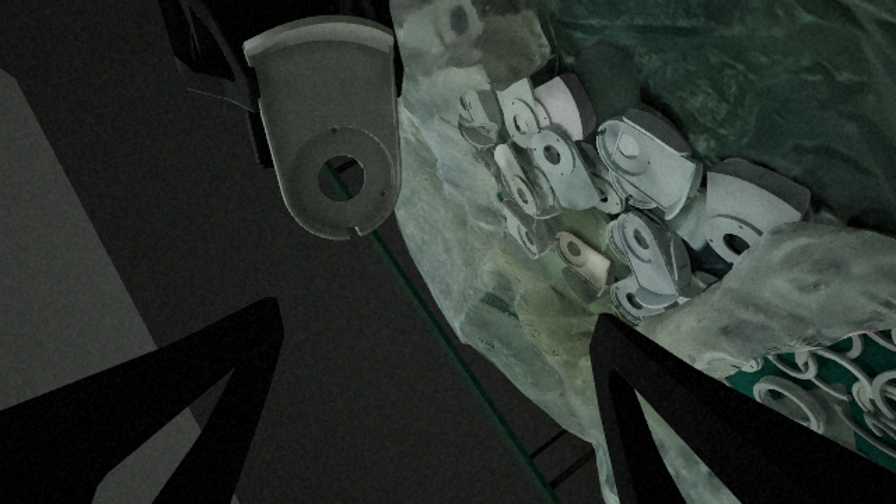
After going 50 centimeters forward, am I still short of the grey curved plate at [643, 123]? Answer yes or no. no
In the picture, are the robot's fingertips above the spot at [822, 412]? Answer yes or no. yes
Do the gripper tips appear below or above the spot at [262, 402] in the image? above
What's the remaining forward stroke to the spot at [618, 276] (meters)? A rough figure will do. 0.30 meters
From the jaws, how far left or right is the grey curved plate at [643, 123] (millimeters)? right: 139 millimeters
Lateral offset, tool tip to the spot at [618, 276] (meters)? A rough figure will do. right: 0.19 meters
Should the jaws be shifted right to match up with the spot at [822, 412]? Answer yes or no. yes
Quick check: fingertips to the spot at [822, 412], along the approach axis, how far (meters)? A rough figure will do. 0.12 meters
